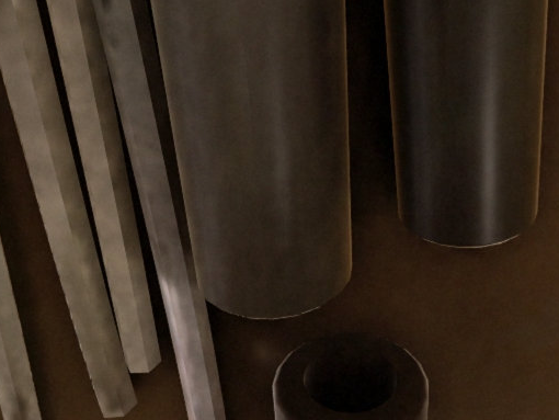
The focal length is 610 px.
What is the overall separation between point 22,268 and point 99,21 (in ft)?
0.134

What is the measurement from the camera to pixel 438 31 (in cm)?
6.0

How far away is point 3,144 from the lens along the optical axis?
3.31 inches

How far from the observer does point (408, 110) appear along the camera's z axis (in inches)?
2.62

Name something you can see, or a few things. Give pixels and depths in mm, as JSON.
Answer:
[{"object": "long grey socket", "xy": [236, 26], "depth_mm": 56}, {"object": "short metal tube", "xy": [372, 381], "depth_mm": 82}]

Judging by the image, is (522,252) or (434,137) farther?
(522,252)

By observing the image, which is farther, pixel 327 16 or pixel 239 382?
pixel 239 382

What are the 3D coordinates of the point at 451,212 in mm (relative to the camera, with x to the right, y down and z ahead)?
(20, 0, 69)

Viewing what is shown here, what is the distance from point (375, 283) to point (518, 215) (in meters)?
0.029

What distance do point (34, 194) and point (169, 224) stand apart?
0.066 ft

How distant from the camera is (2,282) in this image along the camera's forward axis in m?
0.088

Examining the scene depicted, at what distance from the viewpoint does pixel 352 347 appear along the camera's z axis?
0.080 m

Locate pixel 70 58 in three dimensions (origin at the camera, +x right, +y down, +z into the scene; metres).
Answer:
(-0.024, -0.018, 0.073)

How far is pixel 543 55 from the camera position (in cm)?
6.3

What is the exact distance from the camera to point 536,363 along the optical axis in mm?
99

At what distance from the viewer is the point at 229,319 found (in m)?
0.097
